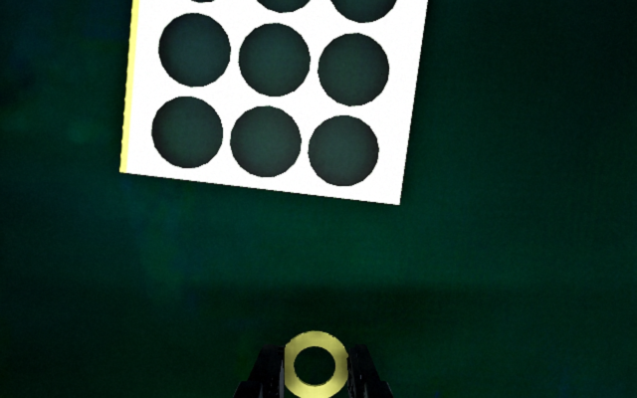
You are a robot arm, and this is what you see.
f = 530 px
Question: I'm wondering how far the spot at pixel (43, 182) is from the spot at pixel (132, 230). Give it in meters. Tell me briefly.
Answer: roughly 0.037 m

Question: Give the depth of the spot at pixel (297, 161) relative to the camera. Give it in meters. Answer in a sentence.
Answer: I'd say 0.191 m.

Question: Give me the range from the camera to the spot at pixel (214, 278). Give it in meters. Answer in a sentence.
Answer: The spot at pixel (214, 278) sits about 0.202 m away.

Question: Let me know the depth of the spot at pixel (132, 230). Give it in meters. Answer in a sentence.
Answer: The spot at pixel (132, 230) sits about 0.199 m away.

